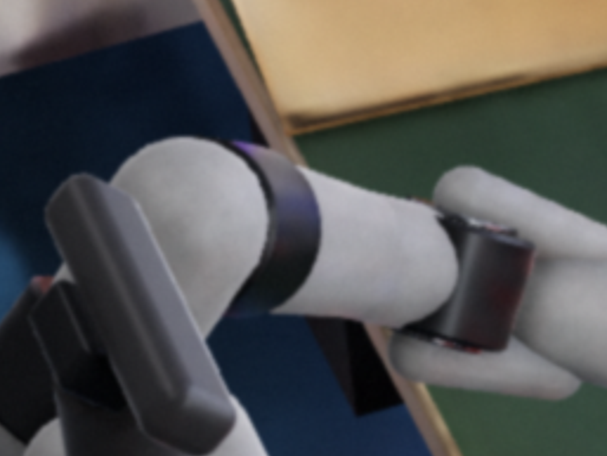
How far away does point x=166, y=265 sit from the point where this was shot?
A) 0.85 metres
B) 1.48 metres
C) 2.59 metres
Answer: C)
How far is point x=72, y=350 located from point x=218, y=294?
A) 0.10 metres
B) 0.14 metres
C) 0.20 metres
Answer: C)
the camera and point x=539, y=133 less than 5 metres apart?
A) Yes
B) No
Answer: A)
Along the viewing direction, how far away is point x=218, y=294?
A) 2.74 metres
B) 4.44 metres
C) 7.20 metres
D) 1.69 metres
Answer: A)
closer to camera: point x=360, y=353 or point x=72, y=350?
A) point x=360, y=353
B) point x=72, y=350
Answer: B)
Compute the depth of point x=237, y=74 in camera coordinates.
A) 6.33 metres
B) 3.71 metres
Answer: B)
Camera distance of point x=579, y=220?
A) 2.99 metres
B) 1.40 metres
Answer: A)
